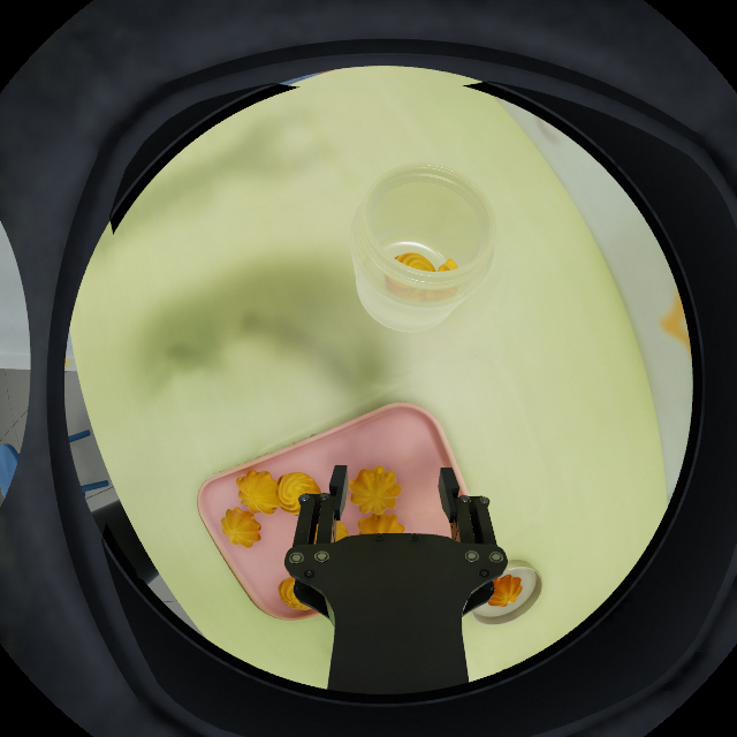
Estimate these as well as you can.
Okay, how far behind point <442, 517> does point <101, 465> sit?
76 cm
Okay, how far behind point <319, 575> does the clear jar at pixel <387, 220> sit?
11 cm
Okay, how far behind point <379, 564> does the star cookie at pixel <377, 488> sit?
13 cm
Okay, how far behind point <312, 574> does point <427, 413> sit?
15 cm
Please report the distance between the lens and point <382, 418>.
26 cm
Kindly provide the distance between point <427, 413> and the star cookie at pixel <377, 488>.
7 cm
